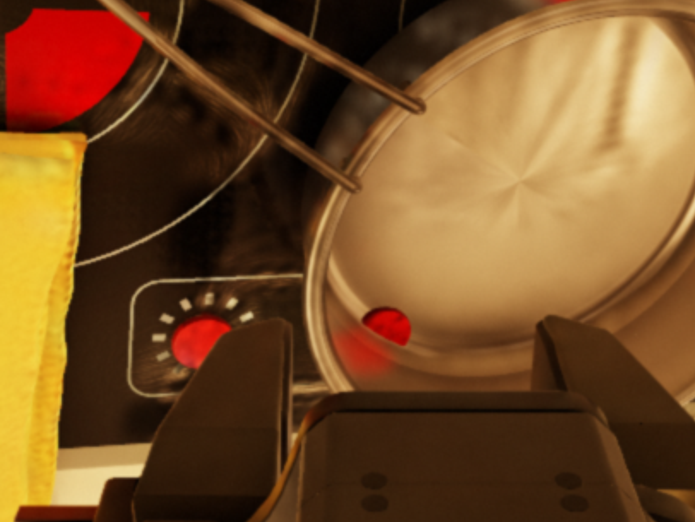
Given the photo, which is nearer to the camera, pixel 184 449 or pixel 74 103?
pixel 184 449

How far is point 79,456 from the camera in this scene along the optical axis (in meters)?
0.248

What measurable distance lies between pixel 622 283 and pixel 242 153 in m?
0.091

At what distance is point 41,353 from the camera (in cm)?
22.5

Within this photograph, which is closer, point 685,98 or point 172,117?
point 172,117

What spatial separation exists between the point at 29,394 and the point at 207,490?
0.314 ft

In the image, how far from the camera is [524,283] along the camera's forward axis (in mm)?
251

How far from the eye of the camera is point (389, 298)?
0.245 meters

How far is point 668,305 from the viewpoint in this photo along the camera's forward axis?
25.4 cm

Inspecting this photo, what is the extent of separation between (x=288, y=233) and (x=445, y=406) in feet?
0.401

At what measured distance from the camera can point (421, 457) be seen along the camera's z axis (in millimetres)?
104

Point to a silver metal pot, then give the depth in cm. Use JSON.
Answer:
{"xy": [589, 211], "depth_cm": 24.5}

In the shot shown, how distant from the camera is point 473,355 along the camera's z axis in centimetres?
25.8

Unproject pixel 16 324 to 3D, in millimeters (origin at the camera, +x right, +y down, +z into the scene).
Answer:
(-58, 11, 214)

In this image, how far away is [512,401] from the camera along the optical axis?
0.112 metres

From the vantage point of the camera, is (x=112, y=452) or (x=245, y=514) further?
(x=112, y=452)

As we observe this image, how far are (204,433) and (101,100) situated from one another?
0.262 feet

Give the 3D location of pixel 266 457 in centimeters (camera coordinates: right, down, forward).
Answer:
(-1.0, 2.3, 14.3)
